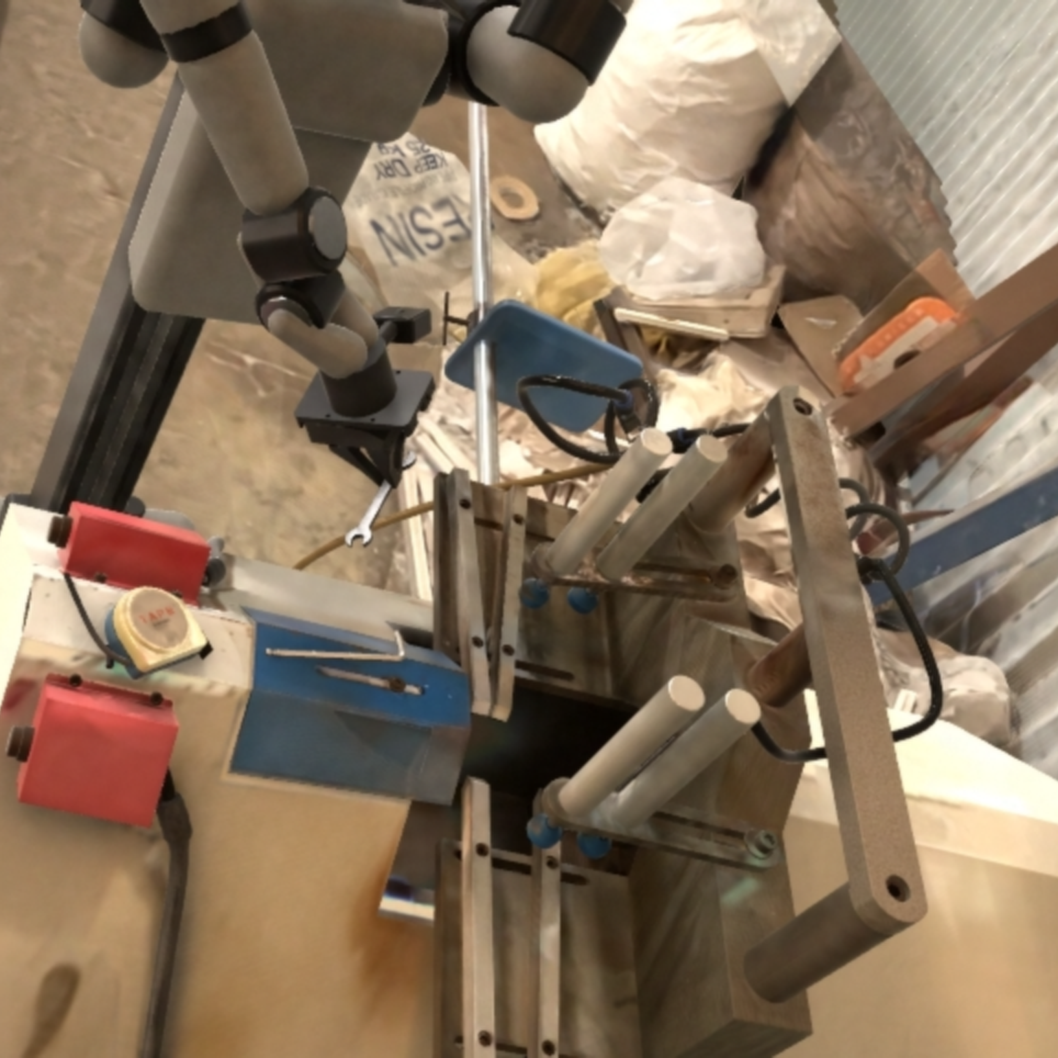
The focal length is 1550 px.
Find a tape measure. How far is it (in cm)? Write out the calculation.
Pixel: (169, 630)
Endpoints: (93, 641), (169, 593)
Span in pixels = √((169 − 93)² + (641 − 593)²) = 90 px
Actual span ≈ 6.8 cm
Depth = focal length × actual span / span in pixels = 1550 × 6.8 / 90 = 117.1 cm
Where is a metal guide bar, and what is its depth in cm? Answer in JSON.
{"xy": [465, 621], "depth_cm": 134.1}
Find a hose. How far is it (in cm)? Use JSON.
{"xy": [939, 693], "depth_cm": 115.0}
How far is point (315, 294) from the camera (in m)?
1.164
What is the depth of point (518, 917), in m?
1.207
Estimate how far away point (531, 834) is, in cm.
114.5
